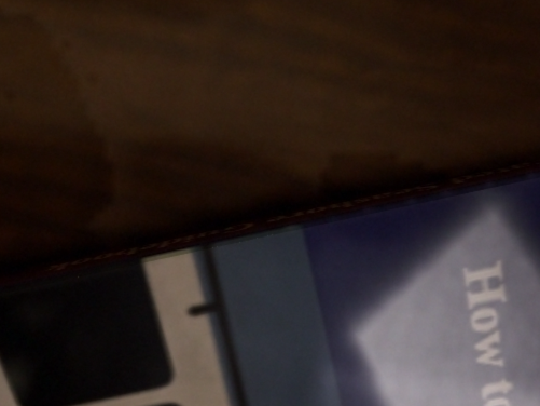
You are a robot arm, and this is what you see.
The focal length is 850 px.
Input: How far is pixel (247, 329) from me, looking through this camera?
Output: 4.0 inches.
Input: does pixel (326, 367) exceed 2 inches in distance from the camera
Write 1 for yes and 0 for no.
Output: 1
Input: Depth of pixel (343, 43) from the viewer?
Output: Close to 3.8 inches.
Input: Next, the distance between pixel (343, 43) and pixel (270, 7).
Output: Just about 0.4 inches.
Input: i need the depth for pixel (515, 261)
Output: 3.9 inches.
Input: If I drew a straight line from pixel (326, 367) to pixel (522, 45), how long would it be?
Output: Roughly 1.8 inches in a straight line.
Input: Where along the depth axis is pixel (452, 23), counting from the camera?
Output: Depth: 3.8 inches.
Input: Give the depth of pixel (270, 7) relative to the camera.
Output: Approximately 3.8 inches.
